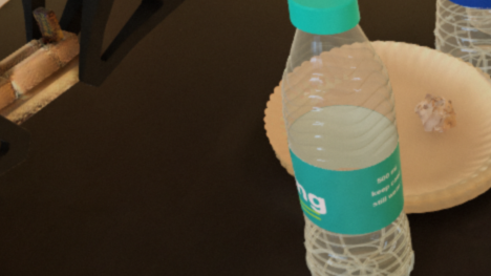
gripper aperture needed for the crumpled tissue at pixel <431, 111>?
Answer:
Roughly 1.0 inches.
